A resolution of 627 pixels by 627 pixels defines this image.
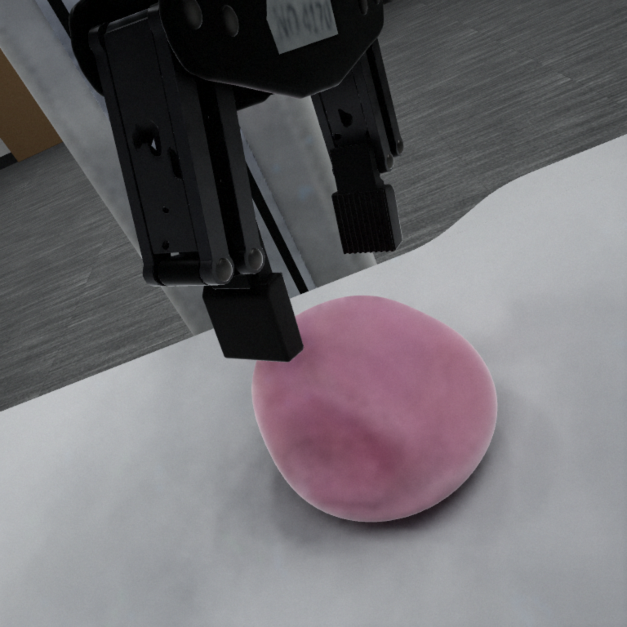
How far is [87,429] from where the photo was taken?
25.0cm

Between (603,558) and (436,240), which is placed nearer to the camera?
(603,558)

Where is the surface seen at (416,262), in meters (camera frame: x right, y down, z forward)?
(0.045, -0.022, 0.252)

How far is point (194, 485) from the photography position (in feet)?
0.657

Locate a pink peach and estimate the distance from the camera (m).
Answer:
(371, 452), 0.151 m

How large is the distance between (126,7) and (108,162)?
0.460 metres

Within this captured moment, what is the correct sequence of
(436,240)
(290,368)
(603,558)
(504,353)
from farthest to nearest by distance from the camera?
1. (436,240)
2. (504,353)
3. (290,368)
4. (603,558)

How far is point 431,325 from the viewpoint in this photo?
160 millimetres

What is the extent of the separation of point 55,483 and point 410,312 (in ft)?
0.531

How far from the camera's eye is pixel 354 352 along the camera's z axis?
0.501 feet

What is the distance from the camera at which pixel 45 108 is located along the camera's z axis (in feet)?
1.654

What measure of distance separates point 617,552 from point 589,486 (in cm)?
1.8

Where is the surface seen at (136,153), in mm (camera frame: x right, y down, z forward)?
(-33, -30, 107)

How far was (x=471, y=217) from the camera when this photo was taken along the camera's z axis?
262mm

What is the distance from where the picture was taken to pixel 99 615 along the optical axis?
17.4cm

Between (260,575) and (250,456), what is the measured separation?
0.045 meters

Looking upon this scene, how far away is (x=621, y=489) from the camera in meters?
0.144

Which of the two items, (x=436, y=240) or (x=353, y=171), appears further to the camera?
(x=436, y=240)
